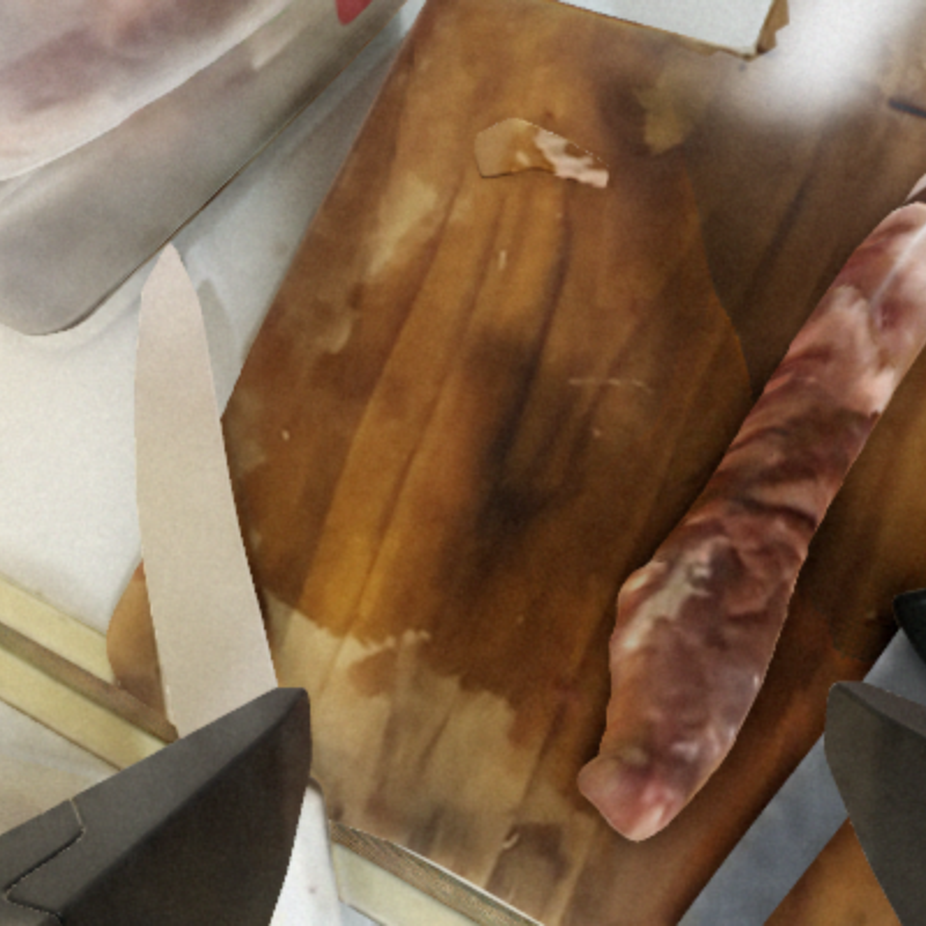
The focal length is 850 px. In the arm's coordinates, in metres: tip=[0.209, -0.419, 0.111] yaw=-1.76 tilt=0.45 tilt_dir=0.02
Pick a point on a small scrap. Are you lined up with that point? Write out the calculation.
Small scrap: pixel (531, 151)
Where the gripper would land: (575, 687)
Gap right in the image ≈ -0.012 m
Gap up in the image ≈ 0.186 m
Image right, in the arm's axes = (cos(yaw), sin(yaw)) = (cos(-1.76), sin(-1.76)) = (-0.188, -0.982)
Image up, in the arm's axes = (-sin(yaw), cos(yaw)) = (0.982, -0.188)
Move = gap right · image right + gap up · image up = -0.012 · (-0.188, -0.982) + 0.186 · (0.982, -0.188) = (0.185, -0.023) m
New position = tip + move = (0.209, -0.419) + (0.185, -0.023) = (0.394, -0.442) m
Distance to move = √(0.185² + (-0.023)²) = 0.186 m
Lined up (within 0.02 m)? 0.186 ≥ 0.02, so no
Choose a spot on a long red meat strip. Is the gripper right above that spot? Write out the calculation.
Long red meat strip: pixel (816, 413)
Where the gripper would land: (575, 687)
Gap right in the image ≈ 0.075 m
Gap up in the image ≈ 0.082 m
Image right, in the arm's axes = (cos(yaw), sin(yaw)) = (cos(-1.76), sin(-1.76)) = (-0.188, -0.982)
Image up, in the arm's axes = (-sin(yaw), cos(yaw)) = (0.982, -0.188)
Move = gap right · image right + gap up · image up = 0.075 · (-0.188, -0.982) + 0.082 · (0.982, -0.188) = (0.066, -0.089) m
New position = tip + move = (0.209, -0.419) + (0.066, -0.089) = (0.275, -0.508) m
Distance to move = √(0.066² + (-0.089)²) = 0.111 m
Lined up (within 0.02 m)? 0.111 ≥ 0.02, so no
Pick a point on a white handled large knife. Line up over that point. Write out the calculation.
White handled large knife: pixel (170, 406)
Where the gripper would land: (575, 687)
Gap right in the image ≈ -0.138 m
Gap up in the image ≈ 0.095 m
Image right, in the arm's axes = (cos(yaw), sin(yaw)) = (cos(-1.76), sin(-1.76)) = (-0.188, -0.982)
Image up, in the arm's axes = (-sin(yaw), cos(yaw)) = (0.982, -0.188)
Move = gap right · image right + gap up · image up = -0.138 · (-0.188, -0.982) + 0.095 · (0.982, -0.188) = (0.119, 0.118) m
New position = tip + move = (0.209, -0.419) + (0.119, 0.118) = (0.328, -0.301) m
Distance to move = √(0.119² + 0.118²) = 0.168 m
Lined up before moving (within 0.02 m)? 0.168 ≥ 0.02, so no
